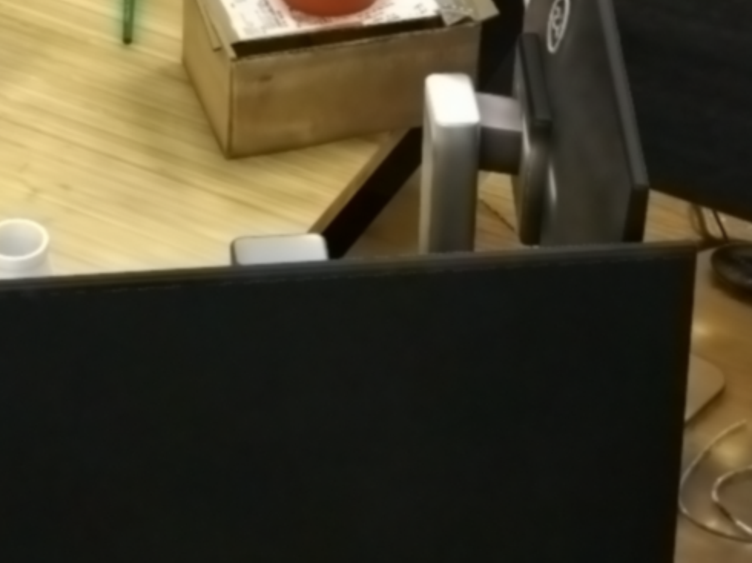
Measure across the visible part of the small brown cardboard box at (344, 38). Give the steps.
True size ≈ 29.3 cm
Opposite edges: (183, 64), (497, 15)
Size in pixels = √((497 - 183)² + (64 - 15)²) = 318 px
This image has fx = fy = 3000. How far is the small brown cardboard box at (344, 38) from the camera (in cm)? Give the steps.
Distance from the camera = focal length · true size / size in pixels = 3000 · 29.3 / 318 = 276.4 cm
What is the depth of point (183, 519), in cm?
206.5
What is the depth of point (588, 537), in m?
2.092
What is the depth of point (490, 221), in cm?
272.2
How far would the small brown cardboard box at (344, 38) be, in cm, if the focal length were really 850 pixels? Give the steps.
Distance from the camera = focal length · true size / size in pixels = 850 · 29.3 / 318 = 78.3 cm
